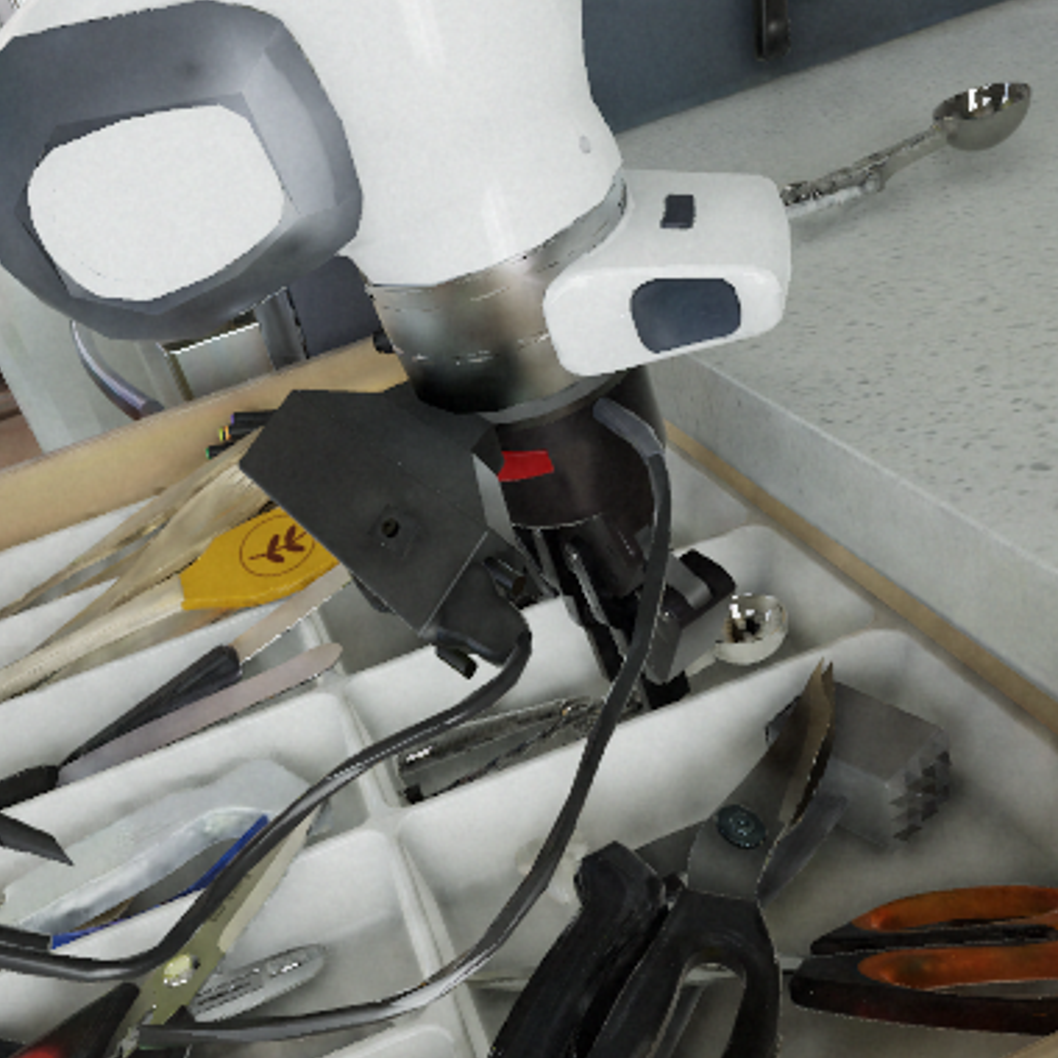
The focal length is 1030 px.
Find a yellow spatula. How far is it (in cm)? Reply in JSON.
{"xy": [263, 555], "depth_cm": 56.1}
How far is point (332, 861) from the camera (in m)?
0.40
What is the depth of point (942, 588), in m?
0.30
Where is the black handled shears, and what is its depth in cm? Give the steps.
Position in the image: (608, 1017)
Edge pixels: (574, 878), (782, 984)
Size in pixels = sqrt((782 - 574)^2 + (984 - 878)^2) = 233 px
Real size ≈ 7.0 cm
Distance = focal length * real size / size in pixels = 1030 * 7.0 / 233 = 30.9 cm
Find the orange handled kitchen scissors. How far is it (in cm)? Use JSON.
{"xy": [900, 975], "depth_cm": 30.9}
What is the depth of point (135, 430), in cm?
69.7
